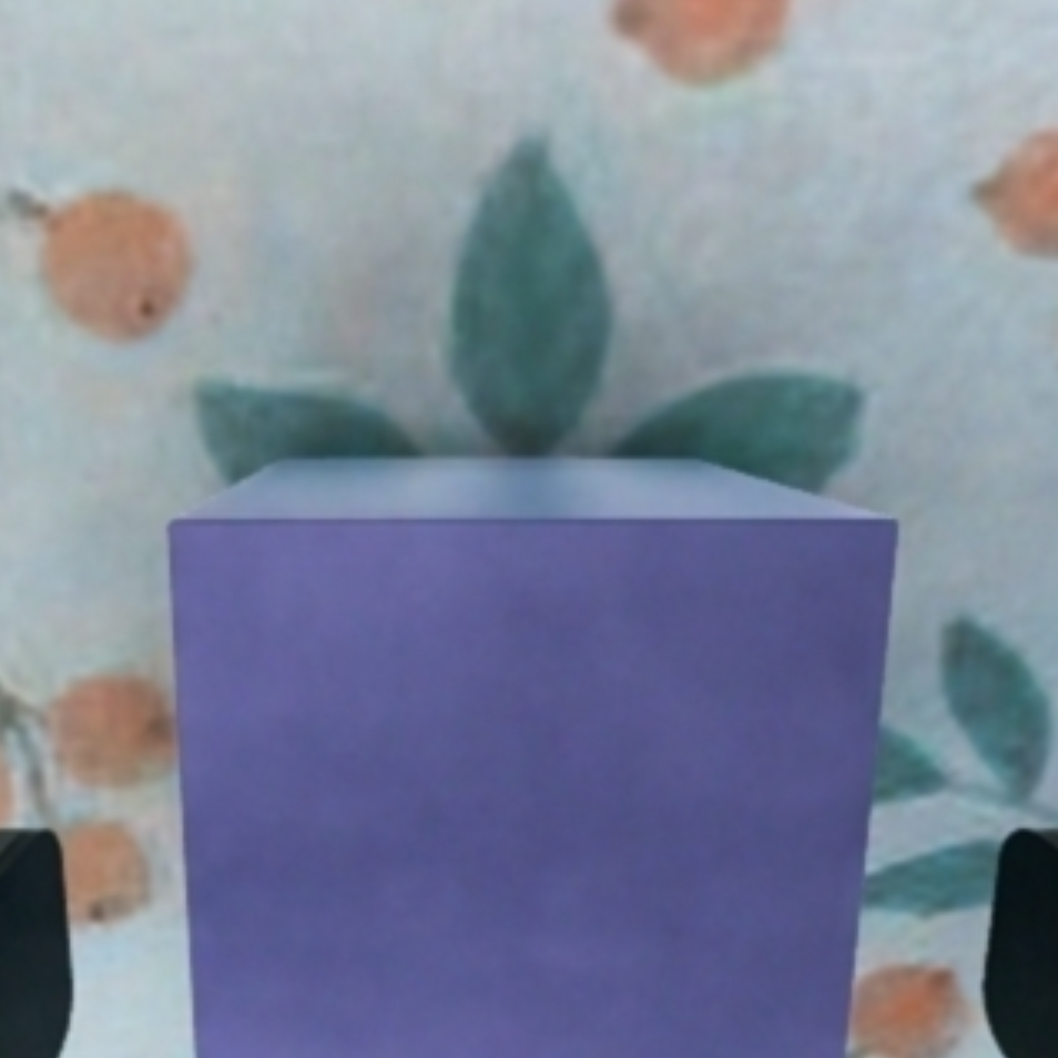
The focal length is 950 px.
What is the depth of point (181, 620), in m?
0.093
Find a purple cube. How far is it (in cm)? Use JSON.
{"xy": [504, 680], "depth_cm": 9.4}
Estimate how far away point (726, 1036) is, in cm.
10.2
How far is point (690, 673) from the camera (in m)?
0.094
